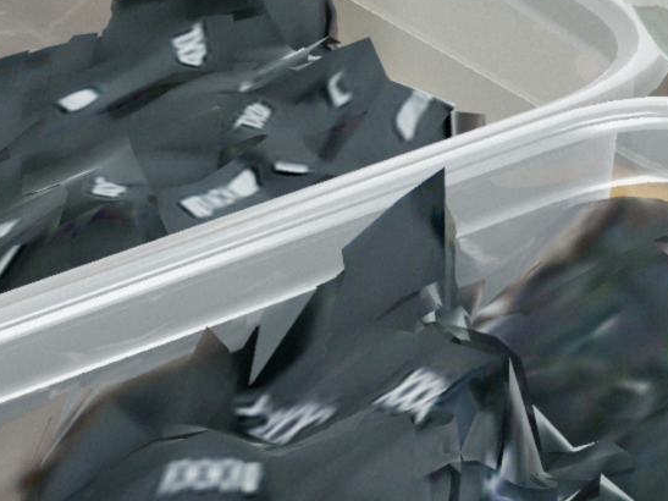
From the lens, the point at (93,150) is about 19 in away.
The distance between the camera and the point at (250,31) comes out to 20 in.
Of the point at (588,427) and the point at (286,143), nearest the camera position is the point at (588,427).
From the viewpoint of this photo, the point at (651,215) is 17 in away.
